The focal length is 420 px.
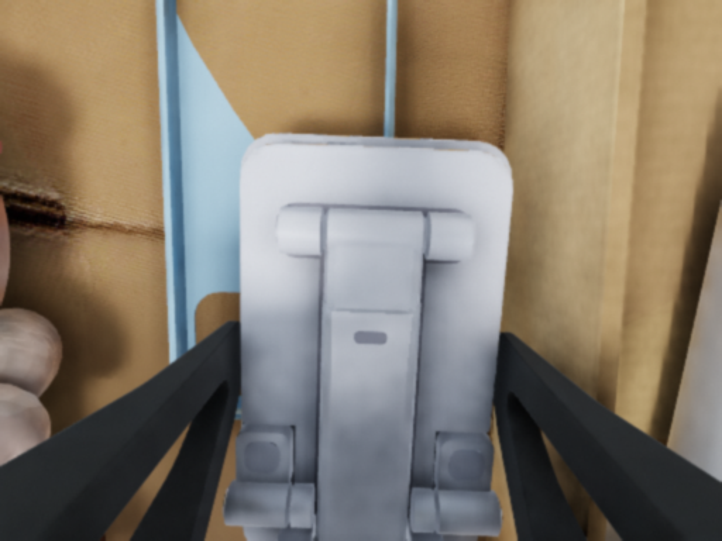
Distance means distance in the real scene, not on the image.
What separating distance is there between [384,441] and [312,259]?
0.153 ft

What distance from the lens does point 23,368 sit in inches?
4.70

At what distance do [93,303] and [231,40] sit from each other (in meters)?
0.102

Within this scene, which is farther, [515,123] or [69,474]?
[515,123]

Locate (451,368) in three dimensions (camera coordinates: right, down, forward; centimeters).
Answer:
(2.2, 2.4, 10.3)

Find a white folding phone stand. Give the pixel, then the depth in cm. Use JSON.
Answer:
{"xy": [382, 254], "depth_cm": 9.3}

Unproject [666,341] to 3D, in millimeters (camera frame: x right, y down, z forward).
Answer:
(74, 17, 101)

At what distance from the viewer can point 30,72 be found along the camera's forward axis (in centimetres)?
13.8

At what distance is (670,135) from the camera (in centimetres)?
9.1

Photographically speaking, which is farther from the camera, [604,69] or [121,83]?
[121,83]

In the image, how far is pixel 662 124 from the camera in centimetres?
9.0

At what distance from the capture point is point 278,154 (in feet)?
0.313

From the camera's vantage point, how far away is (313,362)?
10.3 centimetres

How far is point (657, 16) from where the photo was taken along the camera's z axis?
8.6 cm

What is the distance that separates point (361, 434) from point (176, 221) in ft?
0.305

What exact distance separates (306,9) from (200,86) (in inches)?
1.67

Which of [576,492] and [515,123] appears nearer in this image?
[576,492]

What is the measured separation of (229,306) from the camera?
14.7 cm
